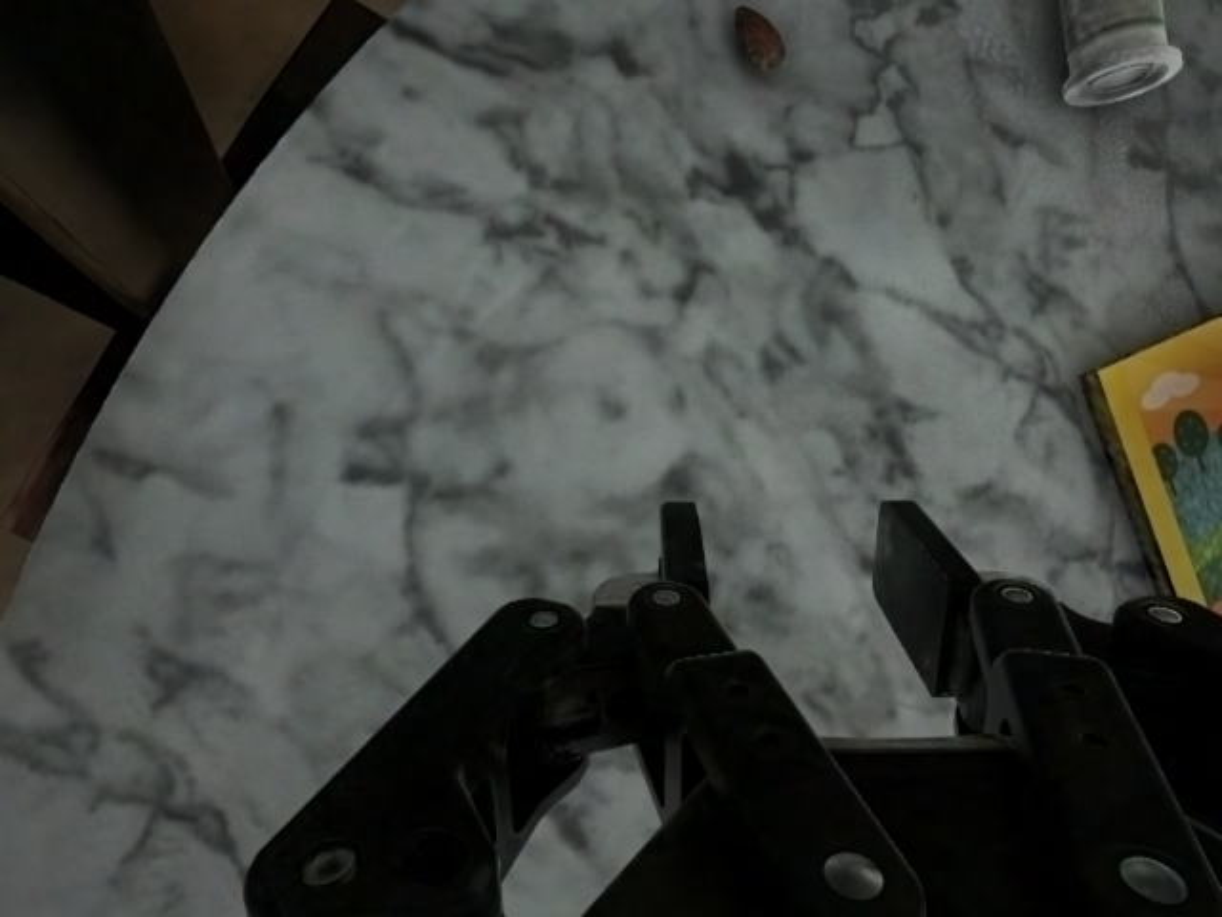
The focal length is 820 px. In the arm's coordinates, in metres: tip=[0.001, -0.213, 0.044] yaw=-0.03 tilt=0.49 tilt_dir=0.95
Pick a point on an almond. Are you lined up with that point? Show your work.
Almond: at (762, 44)
Spot straight below the gripper: (658, 528)
Offset right in the image ≈ 0.034 m
Offset up in the image ≈ 0.149 m
Image right, in the arm's axes = (cos(yaw), sin(yaw)) = (cos(-0.03), sin(-0.03)) = (1.000, -0.030)
Image up, in the arm's axes = (-sin(yaw), cos(yaw)) = (0.030, 1.000)
Move = offset right × image right + offset up × image up = 0.034 × (1.000, -0.030) + 0.149 × (0.030, 1.000) = (0.038, 0.148) m
New position = tip + move = (0.001, -0.213) + (0.038, 0.148) = (0.039, -0.065) m
Distance to move = √(0.038² + 0.148²) = 0.153 m
Lined up (within 0.02 m)? 0.153 ≥ 0.02, so no
